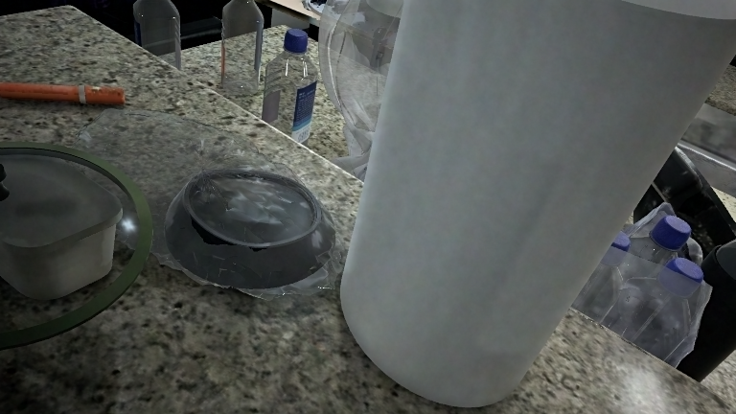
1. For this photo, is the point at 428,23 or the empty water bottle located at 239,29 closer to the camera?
the point at 428,23
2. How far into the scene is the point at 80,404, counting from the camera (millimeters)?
332 mm
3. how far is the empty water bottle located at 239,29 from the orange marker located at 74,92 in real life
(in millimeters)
315 mm
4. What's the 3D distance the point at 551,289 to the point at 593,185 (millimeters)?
77 mm
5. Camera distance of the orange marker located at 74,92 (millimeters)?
568 mm
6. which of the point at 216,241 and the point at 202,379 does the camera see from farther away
the point at 216,241
